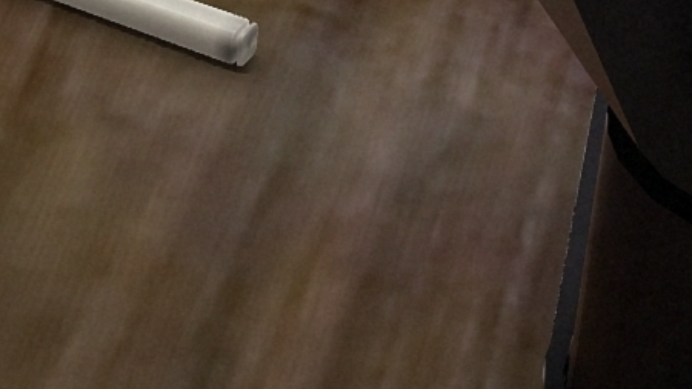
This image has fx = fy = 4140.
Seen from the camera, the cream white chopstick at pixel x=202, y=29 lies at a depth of 768 mm.
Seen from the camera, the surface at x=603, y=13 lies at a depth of 551 mm.
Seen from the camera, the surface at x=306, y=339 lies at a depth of 706 mm.
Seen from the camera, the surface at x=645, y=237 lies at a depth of 613 mm.
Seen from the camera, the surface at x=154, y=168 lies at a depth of 742 mm.
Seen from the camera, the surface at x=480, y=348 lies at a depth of 708 mm.
